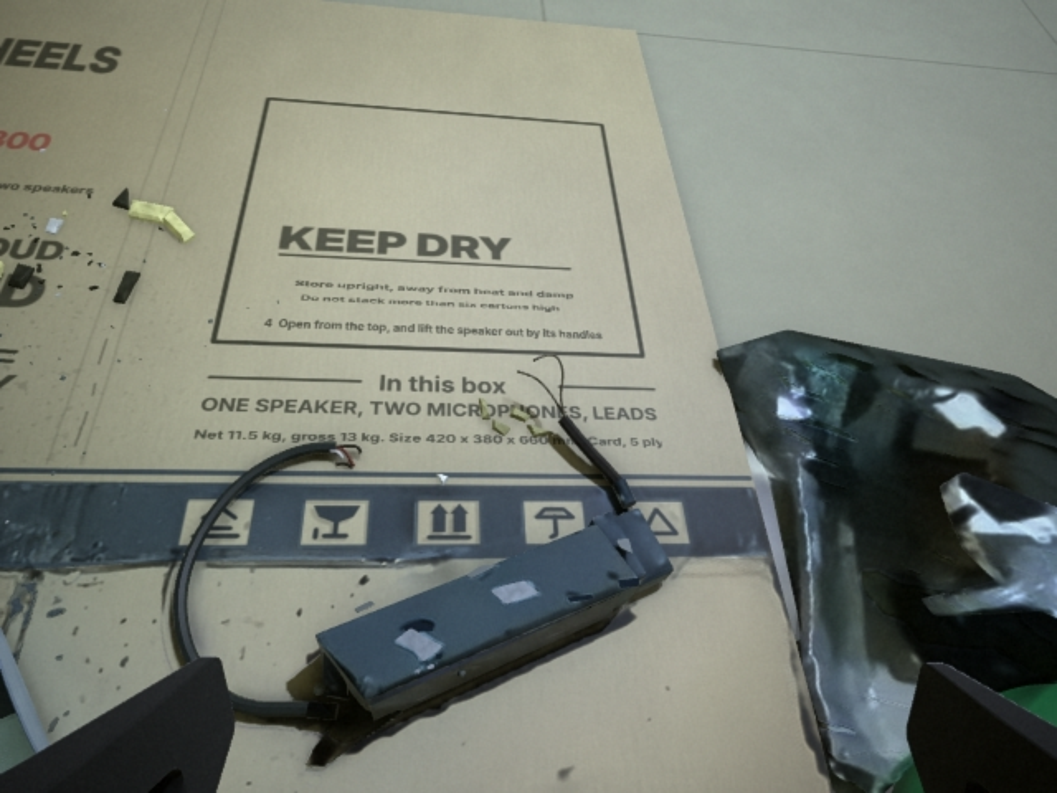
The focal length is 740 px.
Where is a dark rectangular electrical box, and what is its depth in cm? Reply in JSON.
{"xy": [598, 572], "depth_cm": 49.6}
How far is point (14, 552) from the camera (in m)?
0.496
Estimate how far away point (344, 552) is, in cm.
52.5
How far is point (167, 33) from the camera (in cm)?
83.1
